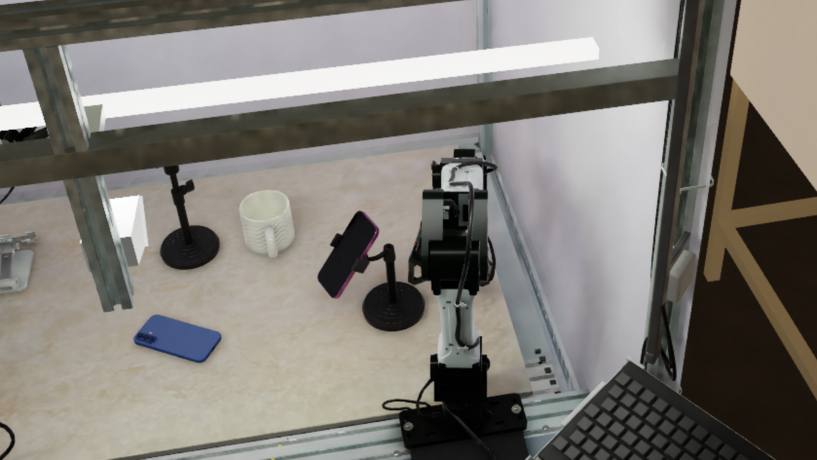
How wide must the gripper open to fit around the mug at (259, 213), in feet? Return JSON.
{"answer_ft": 0.3}

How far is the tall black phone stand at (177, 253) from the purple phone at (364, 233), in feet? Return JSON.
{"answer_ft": 1.5}

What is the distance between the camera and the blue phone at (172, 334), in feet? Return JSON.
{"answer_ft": 6.3}

